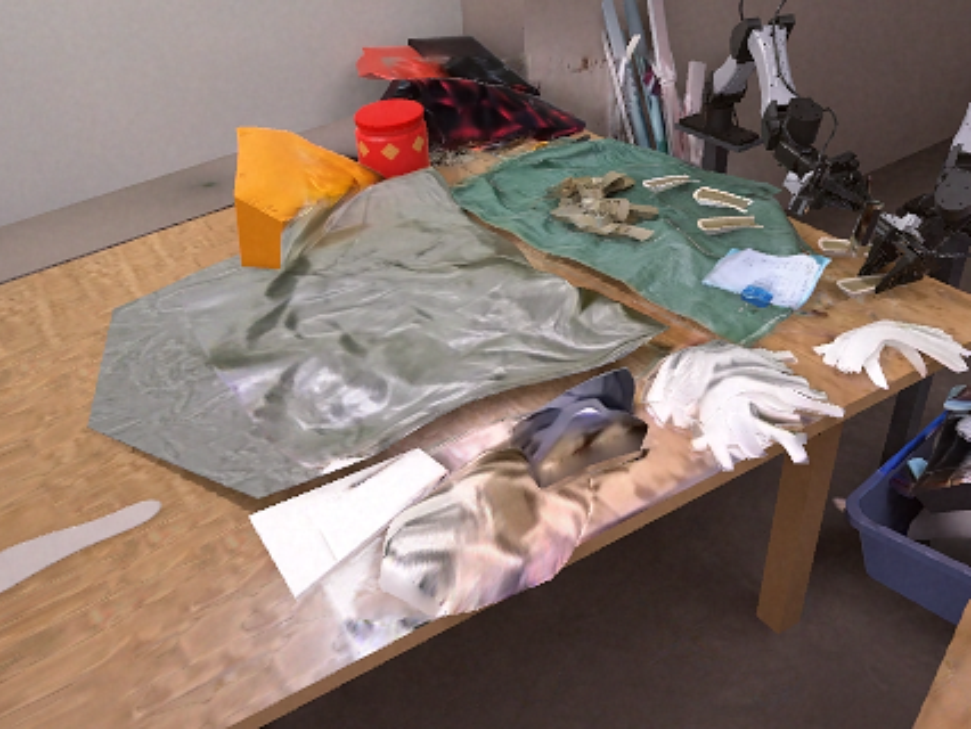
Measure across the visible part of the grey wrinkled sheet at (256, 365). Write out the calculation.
True span ≈ 85.8 cm
Edges: (94, 430), (527, 259)
Span in the image = √((527 - 94)² + (430 - 259)²) = 466 px
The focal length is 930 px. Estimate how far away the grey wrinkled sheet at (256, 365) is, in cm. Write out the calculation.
Distance = focal length · true span / span in the image = 930 · 85.8 / 466 = 171.2 cm
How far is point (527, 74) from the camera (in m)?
2.533
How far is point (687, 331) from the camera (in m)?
1.636
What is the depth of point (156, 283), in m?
1.994
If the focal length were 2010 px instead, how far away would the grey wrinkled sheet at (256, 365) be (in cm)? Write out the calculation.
Distance = focal length · true span / span in the image = 2010 · 85.8 / 466 = 370.1 cm
